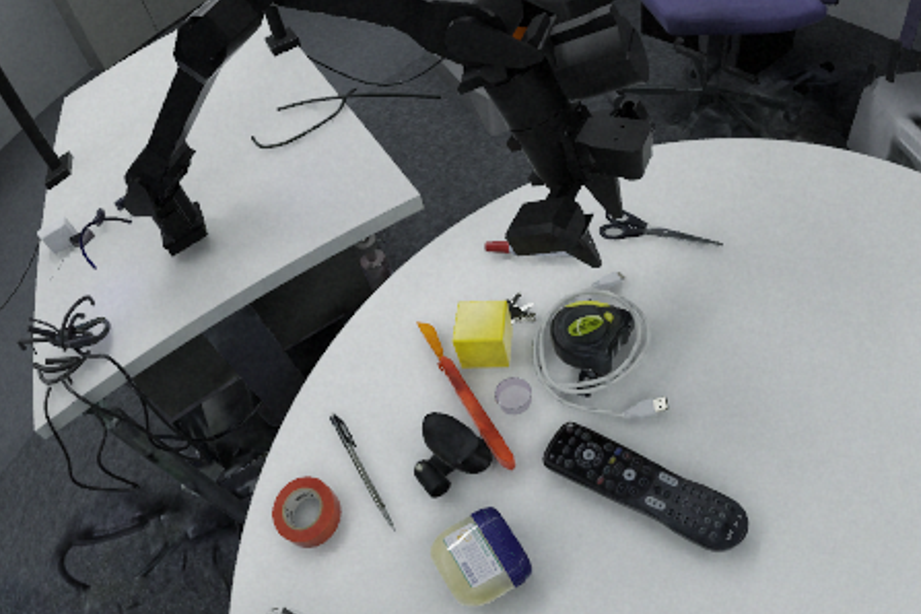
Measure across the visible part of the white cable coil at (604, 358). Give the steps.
Actual size ≈ 11.5 cm
Edges: (544, 388), (651, 335)
Size in the image = √((651 − 544)² + (388 − 335)²) = 119 px
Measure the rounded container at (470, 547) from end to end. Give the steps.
Actual size ≈ 7.1 cm
Edges: (457, 521), (502, 595)
Size in the image = √((502 − 457)² + (595 − 521)²) = 87 px
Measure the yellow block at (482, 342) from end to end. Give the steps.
Actual size ≈ 6.8 cm
Edges: (482, 300), (482, 368)
Size in the image = 368 − 300 = 68 px
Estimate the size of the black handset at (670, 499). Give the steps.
Actual size ≈ 19.2 cm
Edges: (550, 439), (745, 537)
Size in the image = √((745 − 550)² + (537 − 439)²) = 218 px
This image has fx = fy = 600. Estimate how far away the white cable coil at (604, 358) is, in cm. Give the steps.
Depth = focal length × actual size / size in the image = 600 × 11.5 / 119 = 58.0 cm
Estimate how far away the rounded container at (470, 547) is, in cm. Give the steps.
Depth = focal length × actual size / size in the image = 600 × 7.1 / 87 = 49.0 cm
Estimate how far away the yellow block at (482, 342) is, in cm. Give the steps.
Depth = focal length × actual size / size in the image = 600 × 6.8 / 68 = 60.0 cm
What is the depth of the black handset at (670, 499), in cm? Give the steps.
Depth = focal length × actual size / size in the image = 600 × 19.2 / 218 = 52.8 cm
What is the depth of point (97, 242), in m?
0.755
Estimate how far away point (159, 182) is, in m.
0.576
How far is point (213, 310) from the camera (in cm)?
65.3
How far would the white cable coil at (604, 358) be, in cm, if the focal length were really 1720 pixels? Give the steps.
Depth = focal length × actual size / size in the image = 1720 × 11.5 / 119 = 166.2 cm
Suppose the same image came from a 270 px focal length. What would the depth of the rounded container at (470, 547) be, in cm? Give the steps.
Depth = focal length × actual size / size in the image = 270 × 7.1 / 87 = 22.0 cm
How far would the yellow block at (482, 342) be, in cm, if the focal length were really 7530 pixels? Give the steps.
Depth = focal length × actual size / size in the image = 7530 × 6.8 / 68 = 753.0 cm
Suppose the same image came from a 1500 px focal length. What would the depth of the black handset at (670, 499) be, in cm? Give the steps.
Depth = focal length × actual size / size in the image = 1500 × 19.2 / 218 = 132.1 cm
